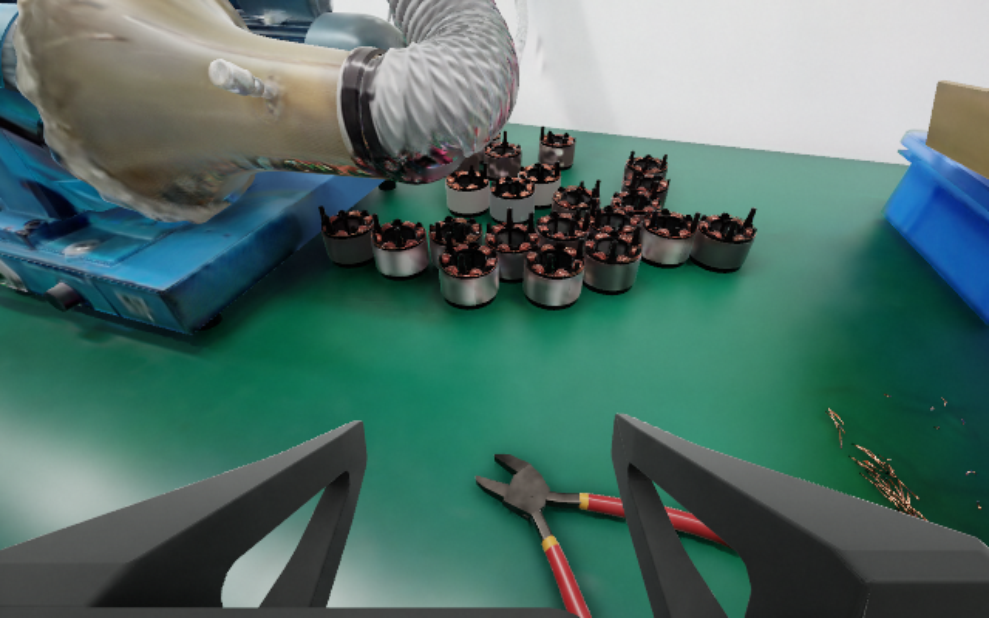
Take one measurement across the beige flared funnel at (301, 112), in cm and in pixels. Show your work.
True size ≈ 27.6 cm
Edge pixels: (39, 112), (511, 112)
Size in pixels = 511 − 39 = 472 px
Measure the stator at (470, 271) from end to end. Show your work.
True size ≈ 4.8 cm
Edge pixels: (438, 271), (499, 271)
Size in pixels = 499 − 438 = 61 px
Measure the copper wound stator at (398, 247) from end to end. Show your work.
True size ≈ 4.7 cm
Edge pixels: (372, 247), (428, 247)
Size in pixels = 428 − 372 = 56 px
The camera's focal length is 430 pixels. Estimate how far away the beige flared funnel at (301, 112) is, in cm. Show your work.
Depth = focal length × true size ÷ size in pixels = 430 × 27.6 ÷ 472 = 25.1 cm
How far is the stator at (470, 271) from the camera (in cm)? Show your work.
Depth = focal length × true size ÷ size in pixels = 430 × 4.8 ÷ 61 = 33.8 cm
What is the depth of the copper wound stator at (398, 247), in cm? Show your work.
Depth = focal length × true size ÷ size in pixels = 430 × 4.7 ÷ 56 = 36.1 cm
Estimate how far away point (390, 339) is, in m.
0.325
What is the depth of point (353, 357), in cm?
31.0
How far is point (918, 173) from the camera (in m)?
0.428
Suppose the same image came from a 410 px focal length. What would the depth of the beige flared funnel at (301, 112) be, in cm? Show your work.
Depth = focal length × true size ÷ size in pixels = 410 × 27.6 ÷ 472 = 24.0 cm
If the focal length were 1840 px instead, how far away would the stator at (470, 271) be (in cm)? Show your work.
Depth = focal length × true size ÷ size in pixels = 1840 × 4.8 ÷ 61 = 144.8 cm
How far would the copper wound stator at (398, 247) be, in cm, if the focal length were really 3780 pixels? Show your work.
Depth = focal length × true size ÷ size in pixels = 3780 × 4.7 ÷ 56 = 317.2 cm
